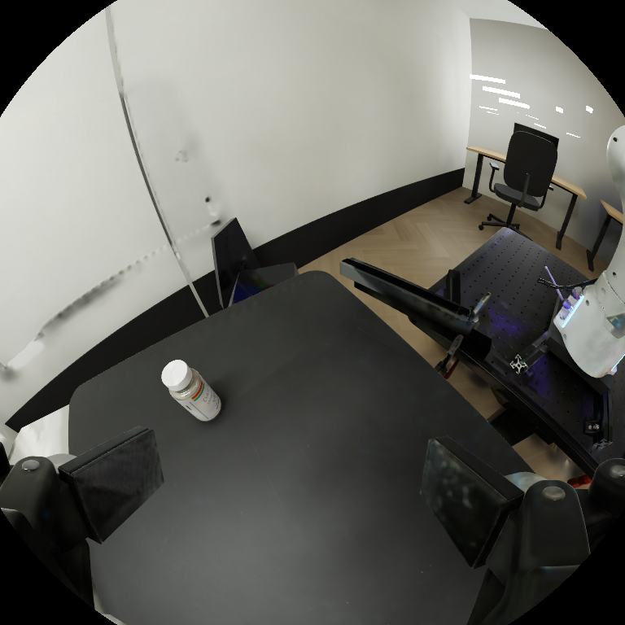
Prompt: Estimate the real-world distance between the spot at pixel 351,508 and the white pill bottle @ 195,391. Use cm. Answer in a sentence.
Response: They're about 24.6cm apart.

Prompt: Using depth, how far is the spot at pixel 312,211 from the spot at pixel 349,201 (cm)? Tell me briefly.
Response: About 37.5cm, straight-line.

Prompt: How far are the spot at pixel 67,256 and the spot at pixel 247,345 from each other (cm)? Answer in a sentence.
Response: I get 110.3cm.

